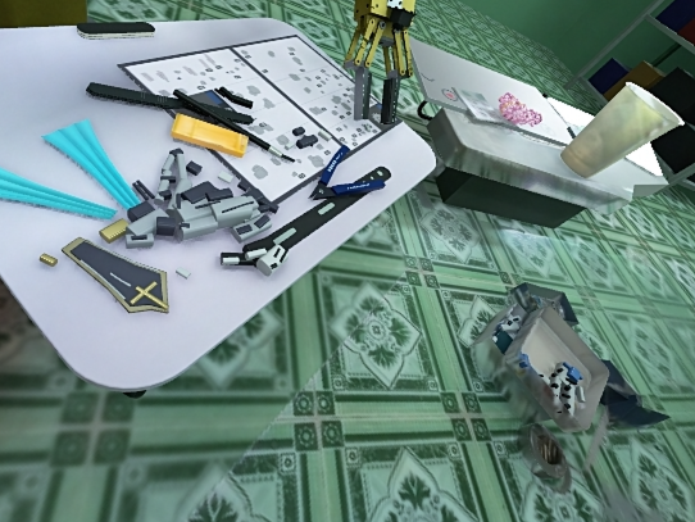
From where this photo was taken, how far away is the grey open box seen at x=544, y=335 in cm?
around 86.7 centimetres
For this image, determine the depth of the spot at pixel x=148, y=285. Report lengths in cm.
around 27.7 centimetres
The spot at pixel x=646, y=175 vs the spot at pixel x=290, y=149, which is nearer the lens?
the spot at pixel x=290, y=149
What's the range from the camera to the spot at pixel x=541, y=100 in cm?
around 124.6 centimetres
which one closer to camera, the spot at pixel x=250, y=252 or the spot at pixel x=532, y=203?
the spot at pixel x=250, y=252
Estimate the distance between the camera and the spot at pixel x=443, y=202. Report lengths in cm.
around 109.9 centimetres
